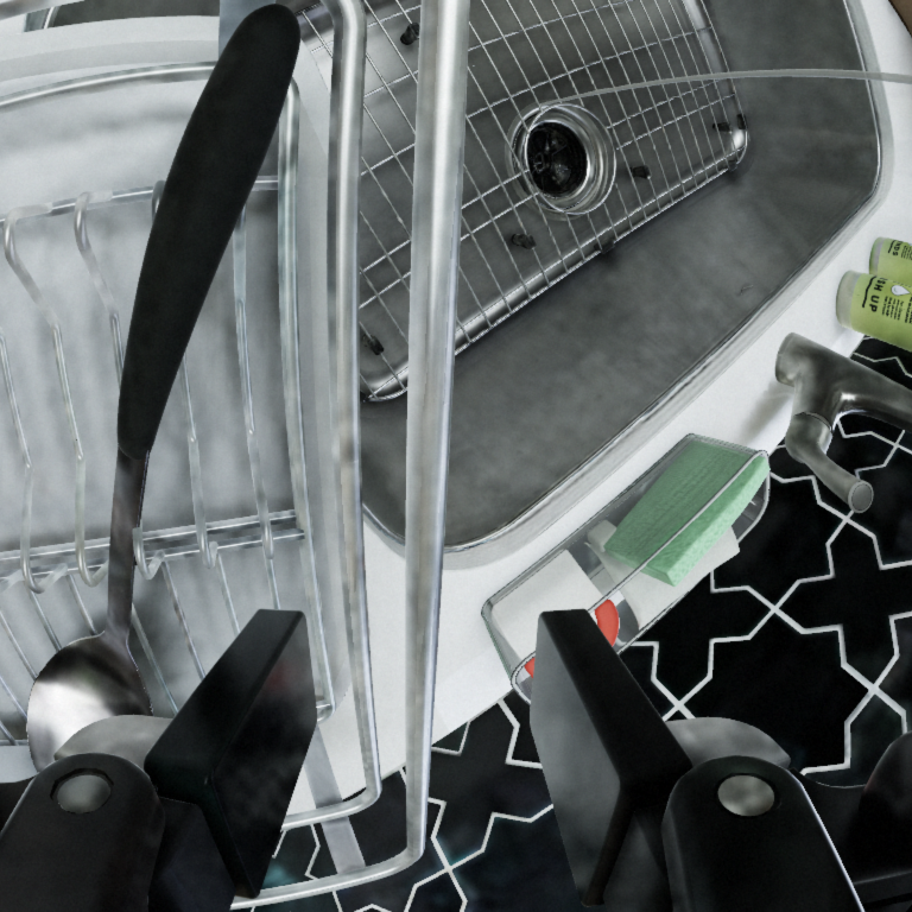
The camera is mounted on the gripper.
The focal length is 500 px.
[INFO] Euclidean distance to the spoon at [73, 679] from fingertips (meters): 0.218
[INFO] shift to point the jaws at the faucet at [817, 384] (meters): 0.299 right, 0.056 up
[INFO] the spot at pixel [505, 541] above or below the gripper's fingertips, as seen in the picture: above
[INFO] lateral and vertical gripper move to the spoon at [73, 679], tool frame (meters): 0.172 left, 0.090 down
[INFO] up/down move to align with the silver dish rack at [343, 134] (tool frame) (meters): 0.104 up
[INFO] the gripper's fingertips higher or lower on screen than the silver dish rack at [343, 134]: lower
